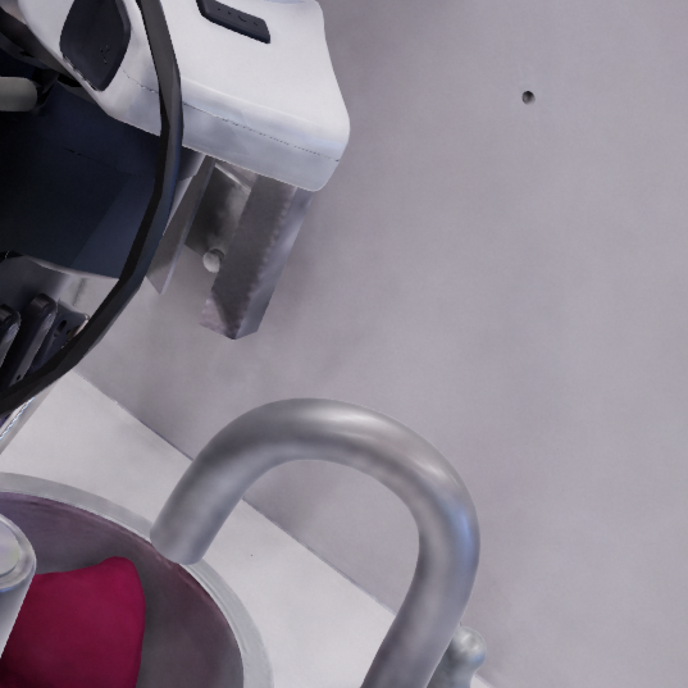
From where the picture was taken, point (242, 119) is about 0.79 m away.
From where the picture was taken, the toy tap spout at (440, 514) is about 0.99 m away.
From where the picture was taken, point (479, 245) is about 1.12 m away.
From where the picture was taken, point (643, 270) is about 1.09 m away.
From where the picture was taken, point (427, 633) is about 1.02 m away.
From where the picture was taken, point (169, 294) is about 1.20 m away.
From the viewpoint of this photo, point (505, 65) is 1.09 m away.
Point (488, 270) has a depth from the camera of 1.12 m.
